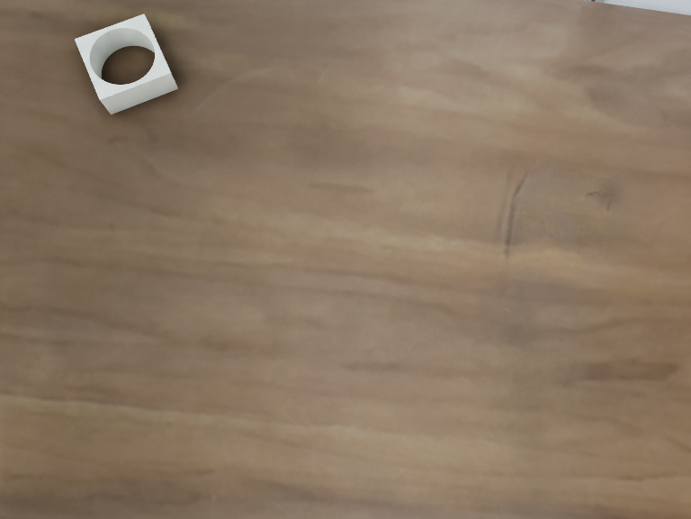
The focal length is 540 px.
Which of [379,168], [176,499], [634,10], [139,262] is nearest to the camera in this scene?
[176,499]

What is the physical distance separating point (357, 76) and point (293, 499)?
0.275 meters

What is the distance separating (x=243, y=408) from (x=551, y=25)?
33.9 cm

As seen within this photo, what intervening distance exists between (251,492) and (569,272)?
9.36 inches

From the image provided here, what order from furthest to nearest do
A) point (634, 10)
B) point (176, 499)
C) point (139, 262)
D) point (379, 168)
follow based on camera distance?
point (634, 10), point (379, 168), point (139, 262), point (176, 499)

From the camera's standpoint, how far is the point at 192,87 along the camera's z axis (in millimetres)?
368

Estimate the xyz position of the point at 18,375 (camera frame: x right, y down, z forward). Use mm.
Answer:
(-193, 68, 320)

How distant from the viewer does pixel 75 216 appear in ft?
1.127

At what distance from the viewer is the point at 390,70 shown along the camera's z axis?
37.8 cm

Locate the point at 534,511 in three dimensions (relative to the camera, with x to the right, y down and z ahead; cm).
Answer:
(11.0, 14.7, 31.7)

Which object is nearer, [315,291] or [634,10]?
[315,291]

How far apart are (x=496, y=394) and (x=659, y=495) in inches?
4.36

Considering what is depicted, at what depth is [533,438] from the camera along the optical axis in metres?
0.326

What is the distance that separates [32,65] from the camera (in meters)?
0.366

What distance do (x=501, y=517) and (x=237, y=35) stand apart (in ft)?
1.158

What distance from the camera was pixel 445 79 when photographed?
378mm

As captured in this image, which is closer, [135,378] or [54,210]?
[135,378]

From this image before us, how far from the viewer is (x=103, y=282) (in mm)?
335

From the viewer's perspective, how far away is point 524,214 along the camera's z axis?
35.8cm

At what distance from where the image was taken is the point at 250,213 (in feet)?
1.146

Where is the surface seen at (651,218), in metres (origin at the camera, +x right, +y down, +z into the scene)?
(0.204, -0.027, 0.362)

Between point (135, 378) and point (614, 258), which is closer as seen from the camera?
point (135, 378)

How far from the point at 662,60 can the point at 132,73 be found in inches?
14.68
